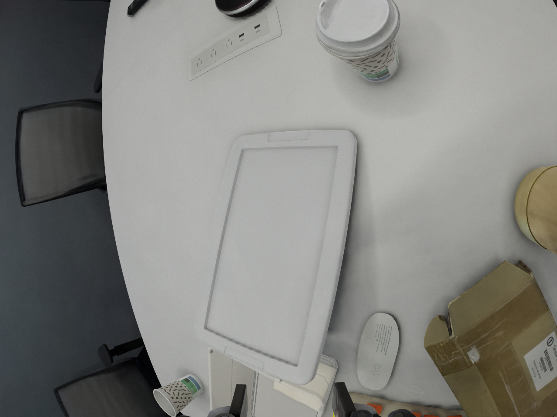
In the wrist-mounted camera's frame, is an up or a down shift needed to point at the coffee cup near (383, 65)? up
If I wanted my jaws lined up with the coffee cup near (383, 65), how far would I slide sideways (m)? No need to be exact. Count right as positive. 0.11
tool tip to the white bin lid near (282, 313), in tool frame
(Unit: m) No need to be exact. Use signs: + is right and down and forward. [0.00, -0.01, 0.17]
Which way should you move, and how far in each direction, so you point directly at the spot at pixel (389, 399) (m)? No need to be exact. Count right and down as positive. [0.18, 0.17]
Relative to my fingertips, how far to the side is the spot at pixel (491, 114) (m)? No need to be exact. Use signs: + is right. 0.25
What is the distance that the fingertips are from the spot at pixel (286, 331) (m)? No need to be exact. 0.17
The coffee cup near (383, 65) — how far ahead of the fingertips along the approach axis (m)? No need to be exact. 0.08
